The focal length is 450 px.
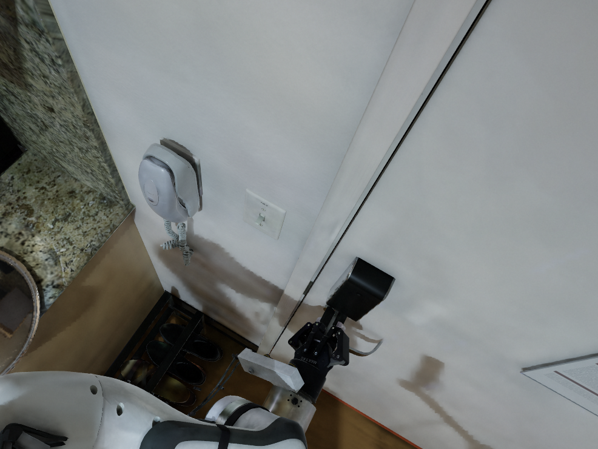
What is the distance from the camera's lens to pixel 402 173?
1.618ft

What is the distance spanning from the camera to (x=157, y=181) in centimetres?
65.8

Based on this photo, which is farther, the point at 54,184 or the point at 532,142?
the point at 54,184

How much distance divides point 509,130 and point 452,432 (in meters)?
1.165

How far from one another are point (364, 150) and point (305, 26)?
14.0 cm

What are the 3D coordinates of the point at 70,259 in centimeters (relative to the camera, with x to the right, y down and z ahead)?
(-48.7, 7.6, 97.2)

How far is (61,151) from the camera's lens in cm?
94.3

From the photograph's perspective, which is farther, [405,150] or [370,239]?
[370,239]

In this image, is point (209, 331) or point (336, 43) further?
point (209, 331)

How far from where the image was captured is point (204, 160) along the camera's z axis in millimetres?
694

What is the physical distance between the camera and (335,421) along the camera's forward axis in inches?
68.20

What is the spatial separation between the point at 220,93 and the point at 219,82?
1.8cm

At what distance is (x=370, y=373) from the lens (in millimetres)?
1224

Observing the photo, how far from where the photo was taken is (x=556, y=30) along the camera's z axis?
0.977ft

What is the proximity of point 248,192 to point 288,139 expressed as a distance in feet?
0.583

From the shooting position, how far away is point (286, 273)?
35.90 inches

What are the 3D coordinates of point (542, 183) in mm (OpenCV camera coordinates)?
(219, -37, 407)
